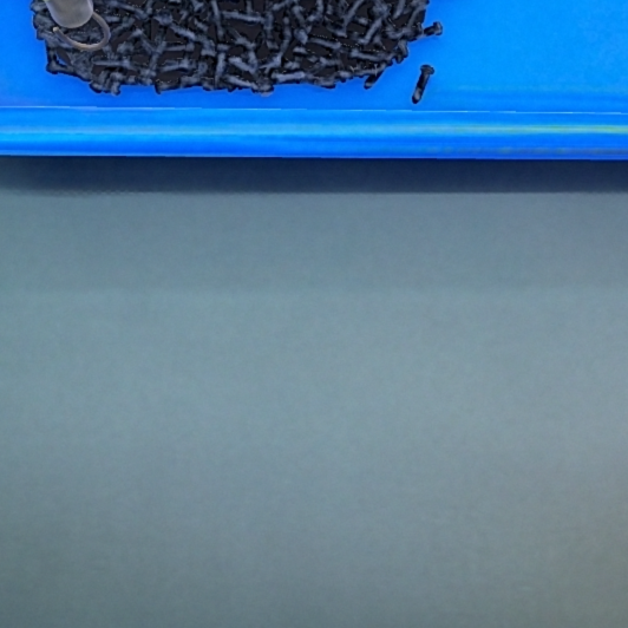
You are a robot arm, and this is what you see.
ok so the surface at (91, 137) and the surface at (477, 48), which one is further away from the camera in this shot
The surface at (477, 48)

How far is it from the surface at (381, 393) over to the surface at (91, 137)?
0.091m

Quick one: depth of the surface at (381, 393)?
0.196m

